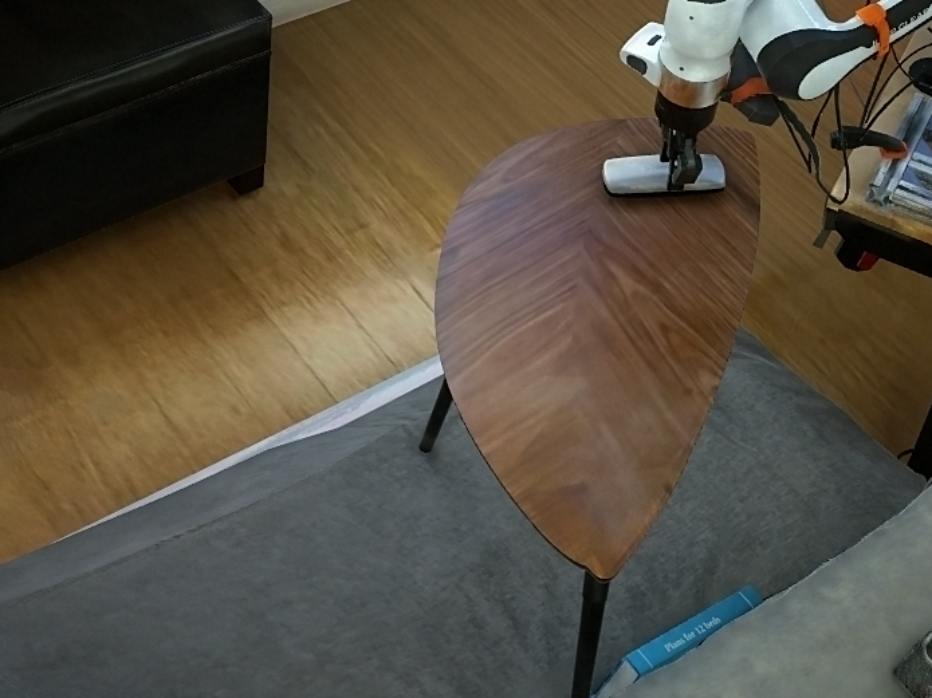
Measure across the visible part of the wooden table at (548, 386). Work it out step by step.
Physical size ≈ 31.8 cm
Opposite edges: (439, 359), (703, 425)
Apparent size = √((703 − 439)² + (425 − 359)²) = 272 px
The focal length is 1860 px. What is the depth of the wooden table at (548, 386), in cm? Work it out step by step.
Depth = focal length × physical size / apparent size = 1860 × 31.8 / 272 = 217.5 cm
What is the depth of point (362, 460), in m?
2.695
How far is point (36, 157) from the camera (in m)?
3.311
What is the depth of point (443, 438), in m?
2.752
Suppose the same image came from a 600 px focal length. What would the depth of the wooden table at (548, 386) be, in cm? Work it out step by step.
Depth = focal length × physical size / apparent size = 600 × 31.8 / 272 = 70.1 cm
